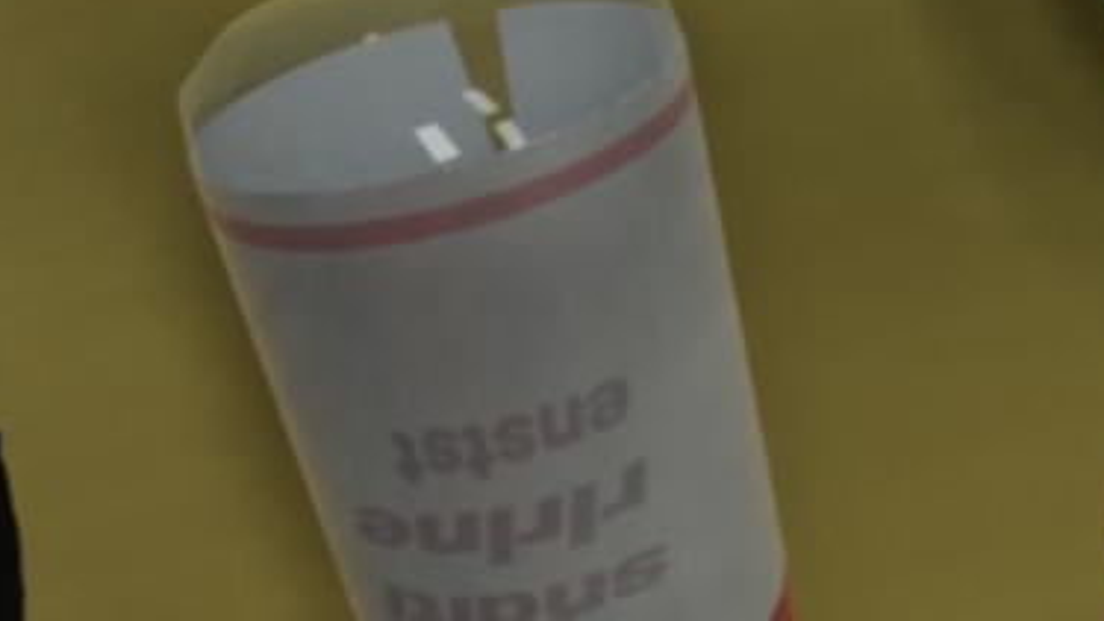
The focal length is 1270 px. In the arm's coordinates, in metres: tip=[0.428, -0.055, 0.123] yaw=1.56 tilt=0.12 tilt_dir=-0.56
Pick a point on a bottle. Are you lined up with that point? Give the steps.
Bottle: at (528, 401)
Going straight down, the gripper lands at: (601, 260)
Error right in the image ≈ -0.008 m
Error up in the image ≈ -0.014 m
Image right, in the arm's axes = (cos(yaw), sin(yaw)) = (cos(1.56), sin(1.56)) = (0.011, 1.000)
Image up, in the arm's axes = (-sin(yaw), cos(yaw)) = (-1.000, 0.011)
Move = error right · image right + error up · image up = -0.008 · (0.011, 1.000) + (-0.014) · (-1.000, 0.011) = (0.014, -0.008) m
New position = tip + move = (0.428, -0.055) + (0.014, -0.008) = (0.442, -0.063) m
Length of the move = √(0.014² + (-0.008)²) = 0.016 m
Lined up (within 0.02 m)? 0.016 < 0.02, so yes
